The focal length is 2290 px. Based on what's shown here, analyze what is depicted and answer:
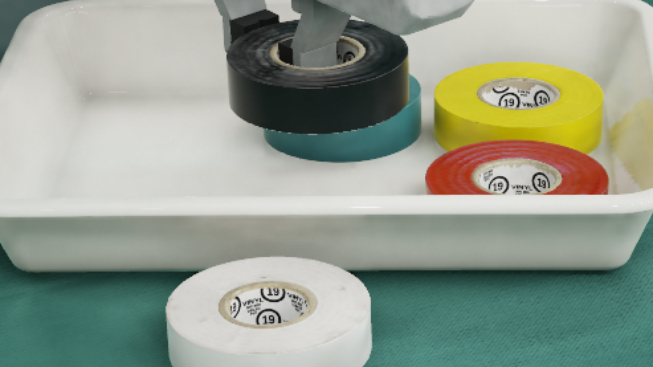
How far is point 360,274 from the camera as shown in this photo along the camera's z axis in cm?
91.4

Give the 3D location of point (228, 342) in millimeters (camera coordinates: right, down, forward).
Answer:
(-36, 58, 830)

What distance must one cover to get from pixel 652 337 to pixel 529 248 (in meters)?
0.064

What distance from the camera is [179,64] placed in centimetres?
107.5

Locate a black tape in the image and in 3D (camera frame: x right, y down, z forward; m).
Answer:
(343, 106), at (0.006, -0.029, 0.862)

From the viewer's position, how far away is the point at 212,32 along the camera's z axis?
1.073 meters

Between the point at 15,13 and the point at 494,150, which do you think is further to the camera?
the point at 15,13

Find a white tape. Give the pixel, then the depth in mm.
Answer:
(311, 339), 829 mm

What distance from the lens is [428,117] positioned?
41.07 inches

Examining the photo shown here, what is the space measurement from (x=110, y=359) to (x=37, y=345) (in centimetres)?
3.2

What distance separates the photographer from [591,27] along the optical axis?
3.483 feet

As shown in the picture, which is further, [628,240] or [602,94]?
[602,94]

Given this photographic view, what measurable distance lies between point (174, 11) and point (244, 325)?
271 mm

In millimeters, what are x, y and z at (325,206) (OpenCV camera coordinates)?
(-1, 9, 874)

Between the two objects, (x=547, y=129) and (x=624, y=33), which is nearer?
(x=547, y=129)

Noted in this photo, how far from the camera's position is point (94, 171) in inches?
39.52

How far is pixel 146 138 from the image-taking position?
1.033m

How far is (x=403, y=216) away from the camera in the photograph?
0.887 metres

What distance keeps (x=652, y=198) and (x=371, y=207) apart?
106 millimetres
